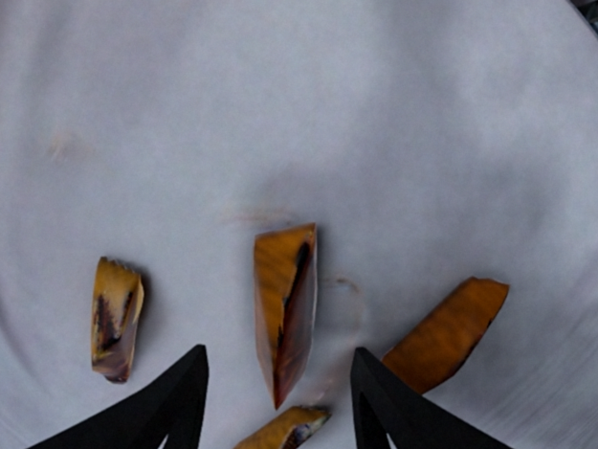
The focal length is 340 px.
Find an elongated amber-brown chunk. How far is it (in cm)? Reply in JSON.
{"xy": [292, 341], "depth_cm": 12.5}
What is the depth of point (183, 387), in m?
0.078
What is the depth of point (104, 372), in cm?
15.4
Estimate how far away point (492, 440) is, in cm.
4.3
